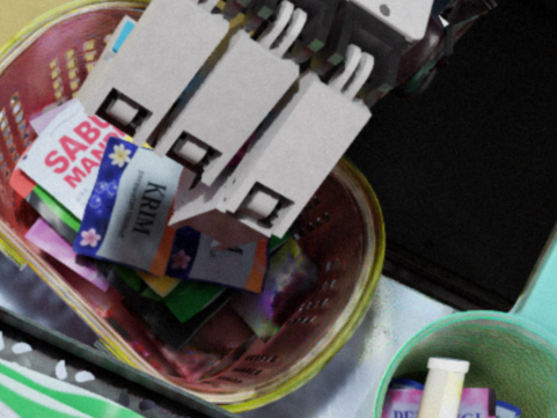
What is the depth value of the spot at (541, 22)?

approx. 1.267 m

Which is closer to the camera if you compare the spot at (549, 117) and the spot at (291, 293)?

the spot at (291, 293)

How far does the spot at (541, 22) sit from the spot at (497, 43)?

approx. 0.064 m

Work out which of the spot at (270, 34) and the spot at (166, 235) is closer to the camera.

the spot at (270, 34)

